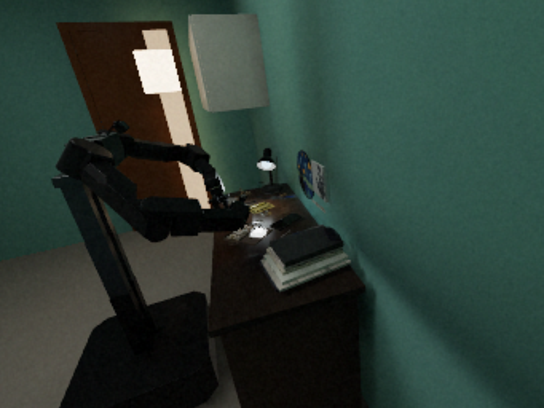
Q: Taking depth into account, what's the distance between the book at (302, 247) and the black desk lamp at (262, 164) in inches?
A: approx. 33.7 in
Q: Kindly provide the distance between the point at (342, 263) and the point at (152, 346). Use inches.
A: approx. 43.7 in
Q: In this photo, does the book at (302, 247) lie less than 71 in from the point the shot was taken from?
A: yes
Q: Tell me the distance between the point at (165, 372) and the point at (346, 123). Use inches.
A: approx. 53.0 in
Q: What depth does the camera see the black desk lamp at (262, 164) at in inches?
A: approx. 67.6 in
